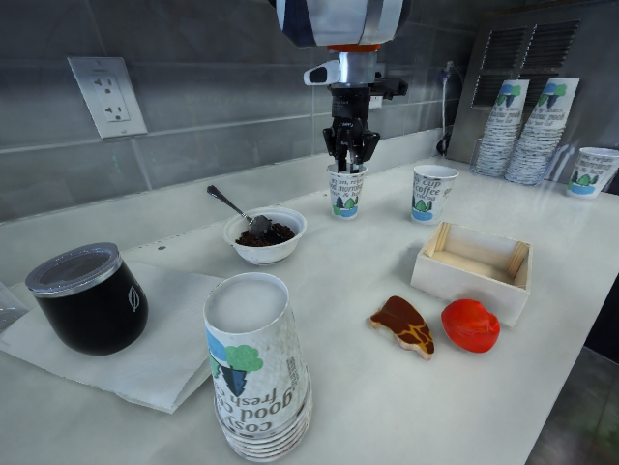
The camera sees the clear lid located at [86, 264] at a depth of 11.2 inches.
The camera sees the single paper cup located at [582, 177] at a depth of 26.0 inches.
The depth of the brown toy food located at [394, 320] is 13.3 inches.
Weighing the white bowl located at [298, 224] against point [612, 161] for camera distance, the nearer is the white bowl located at [298, 224].
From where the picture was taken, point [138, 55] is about 16.5 inches away.
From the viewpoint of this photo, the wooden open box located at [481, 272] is 16.9 inches away.
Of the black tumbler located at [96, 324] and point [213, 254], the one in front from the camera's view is the black tumbler located at [96, 324].
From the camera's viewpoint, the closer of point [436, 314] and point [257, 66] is point [436, 314].
